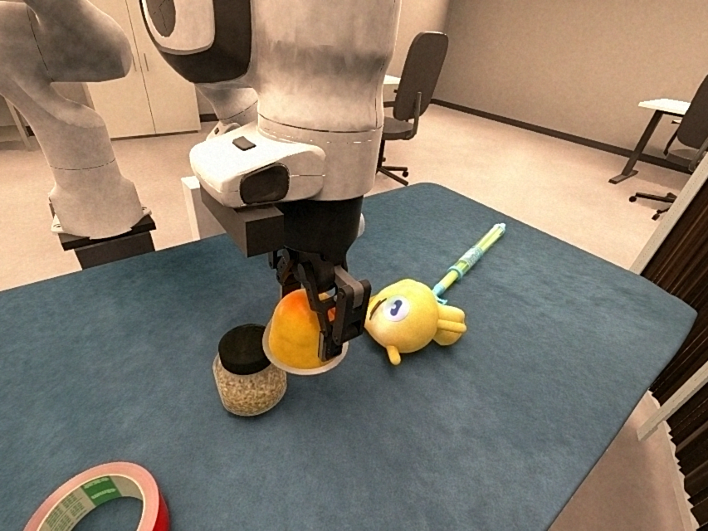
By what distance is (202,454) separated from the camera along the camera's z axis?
0.397 metres

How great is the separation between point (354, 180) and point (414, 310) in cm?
28.3

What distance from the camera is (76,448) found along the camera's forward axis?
15.31 inches

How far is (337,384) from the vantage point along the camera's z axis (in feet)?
1.611

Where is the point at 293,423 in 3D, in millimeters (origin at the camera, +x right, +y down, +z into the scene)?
(-76, 198, 438)

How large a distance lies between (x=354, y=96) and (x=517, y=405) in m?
0.468

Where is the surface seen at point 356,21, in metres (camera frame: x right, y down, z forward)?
(0.001, -0.129, 0.184)

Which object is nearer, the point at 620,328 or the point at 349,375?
the point at 349,375

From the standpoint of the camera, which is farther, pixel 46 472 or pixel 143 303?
pixel 143 303

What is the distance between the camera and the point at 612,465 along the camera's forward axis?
46.49 inches

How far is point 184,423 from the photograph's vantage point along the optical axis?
42.4cm

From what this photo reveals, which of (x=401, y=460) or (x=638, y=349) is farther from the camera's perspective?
(x=638, y=349)

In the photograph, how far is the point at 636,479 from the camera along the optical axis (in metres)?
1.152

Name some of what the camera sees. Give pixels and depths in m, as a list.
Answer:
- red tape roll (134, 479): 0.330 m
- yellow plush toy (396, 323): 0.481 m
- blue yellow toy (497, 230): 0.860 m

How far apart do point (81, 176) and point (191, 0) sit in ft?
2.021

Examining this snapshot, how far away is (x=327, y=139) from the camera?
21.5cm

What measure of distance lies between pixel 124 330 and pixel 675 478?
149.1 cm

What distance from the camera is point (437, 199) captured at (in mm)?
1054
